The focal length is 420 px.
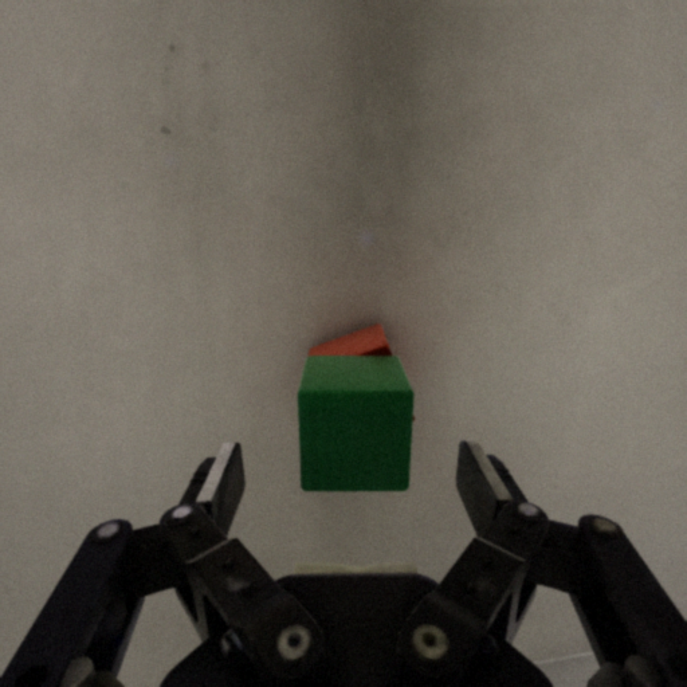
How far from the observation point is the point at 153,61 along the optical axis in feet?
0.752

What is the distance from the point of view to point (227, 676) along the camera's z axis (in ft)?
0.263

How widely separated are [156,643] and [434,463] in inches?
10.96

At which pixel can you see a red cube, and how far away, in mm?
(369,340), 242 mm

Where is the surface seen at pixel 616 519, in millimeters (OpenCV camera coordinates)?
(204, 132, 316)

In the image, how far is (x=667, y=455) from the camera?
30.0 cm

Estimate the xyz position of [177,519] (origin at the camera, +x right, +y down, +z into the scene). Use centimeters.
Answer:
(-4.7, 5.0, 11.9)

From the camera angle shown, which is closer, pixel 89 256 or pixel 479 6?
pixel 479 6

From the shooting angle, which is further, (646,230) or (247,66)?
(646,230)

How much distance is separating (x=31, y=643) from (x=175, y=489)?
23.3cm

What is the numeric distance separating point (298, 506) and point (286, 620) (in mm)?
239

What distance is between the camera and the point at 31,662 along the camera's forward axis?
0.272ft

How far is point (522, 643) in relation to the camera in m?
0.352

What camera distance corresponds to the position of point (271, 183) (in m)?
0.247

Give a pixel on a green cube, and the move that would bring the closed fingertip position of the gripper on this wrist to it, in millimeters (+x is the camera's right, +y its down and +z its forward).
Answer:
(353, 428), offset (1, -6, 1)

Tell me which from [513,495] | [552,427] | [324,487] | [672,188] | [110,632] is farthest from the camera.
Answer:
[552,427]

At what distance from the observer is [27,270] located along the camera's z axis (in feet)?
0.858

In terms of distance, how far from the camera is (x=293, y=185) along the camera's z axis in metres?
0.248

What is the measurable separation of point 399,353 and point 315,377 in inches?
3.88
